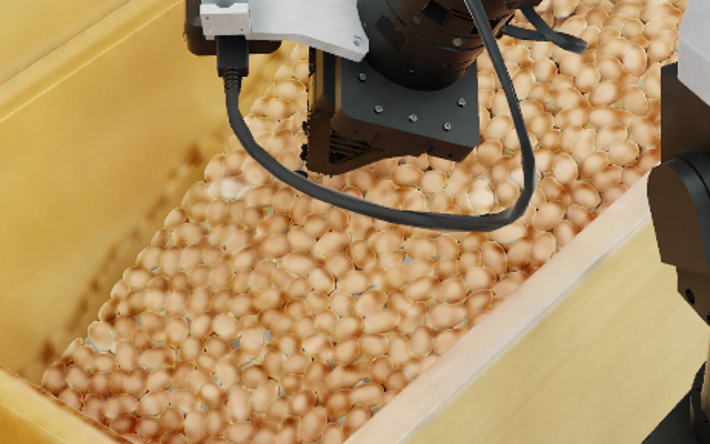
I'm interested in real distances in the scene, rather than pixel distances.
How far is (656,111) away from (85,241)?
0.273 meters

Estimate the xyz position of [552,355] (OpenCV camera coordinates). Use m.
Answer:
(0.079, 0.054, 0.946)

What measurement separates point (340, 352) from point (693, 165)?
1.066 feet

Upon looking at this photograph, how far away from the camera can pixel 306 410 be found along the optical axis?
106.8 cm

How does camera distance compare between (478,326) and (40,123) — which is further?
(40,123)

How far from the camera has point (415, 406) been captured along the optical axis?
2.881ft

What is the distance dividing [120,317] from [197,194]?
7.2 cm

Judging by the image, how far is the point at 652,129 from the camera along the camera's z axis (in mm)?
1076

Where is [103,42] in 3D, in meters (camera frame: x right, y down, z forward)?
(-0.112, -0.081, 1.052)

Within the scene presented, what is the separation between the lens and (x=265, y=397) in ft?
3.527

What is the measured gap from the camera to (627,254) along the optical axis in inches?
37.94

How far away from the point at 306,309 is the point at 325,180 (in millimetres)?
65

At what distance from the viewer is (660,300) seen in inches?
39.91

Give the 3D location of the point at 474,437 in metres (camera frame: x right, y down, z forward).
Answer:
(0.047, 0.084, 0.918)

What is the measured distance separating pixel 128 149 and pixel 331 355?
0.444ft

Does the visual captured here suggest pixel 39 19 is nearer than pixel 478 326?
No

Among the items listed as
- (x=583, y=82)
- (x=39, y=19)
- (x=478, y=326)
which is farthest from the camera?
(x=583, y=82)

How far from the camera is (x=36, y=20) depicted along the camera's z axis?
102.7 centimetres

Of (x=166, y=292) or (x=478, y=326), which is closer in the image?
(x=478, y=326)

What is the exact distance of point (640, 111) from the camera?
1.085 m

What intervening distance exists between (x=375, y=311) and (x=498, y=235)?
0.216 feet

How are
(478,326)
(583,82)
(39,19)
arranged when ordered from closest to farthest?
(478,326)
(39,19)
(583,82)

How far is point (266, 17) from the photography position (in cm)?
98.8
